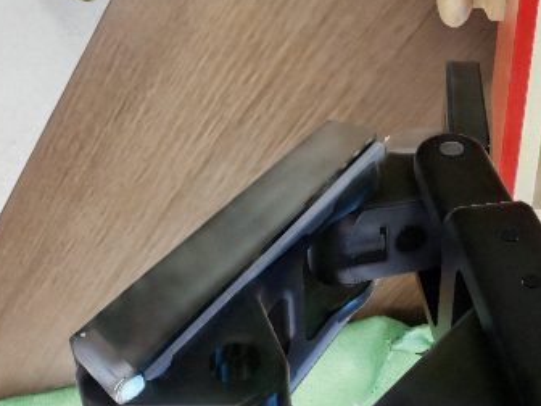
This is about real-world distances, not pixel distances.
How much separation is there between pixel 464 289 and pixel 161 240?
0.28 meters

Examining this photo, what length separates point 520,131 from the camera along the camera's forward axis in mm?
197

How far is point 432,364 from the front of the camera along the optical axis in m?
0.09

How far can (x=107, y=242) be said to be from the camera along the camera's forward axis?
1.248 feet

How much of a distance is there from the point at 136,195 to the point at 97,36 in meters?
0.08

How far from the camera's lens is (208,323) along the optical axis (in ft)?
0.30

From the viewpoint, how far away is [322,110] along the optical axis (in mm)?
313

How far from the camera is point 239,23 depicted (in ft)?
0.98

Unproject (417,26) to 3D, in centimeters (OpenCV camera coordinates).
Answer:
(5.8, -7.0, 28.3)

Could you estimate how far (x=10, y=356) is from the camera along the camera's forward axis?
0.44m

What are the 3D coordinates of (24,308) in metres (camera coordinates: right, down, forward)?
(-0.129, 0.055, 0.419)

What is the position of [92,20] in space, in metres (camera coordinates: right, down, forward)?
(-0.258, -0.269, 1.099)

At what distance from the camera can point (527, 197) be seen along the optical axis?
209 mm

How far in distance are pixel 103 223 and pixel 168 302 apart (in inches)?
11.52

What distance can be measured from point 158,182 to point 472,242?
0.27 m

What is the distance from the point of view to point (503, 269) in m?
0.09
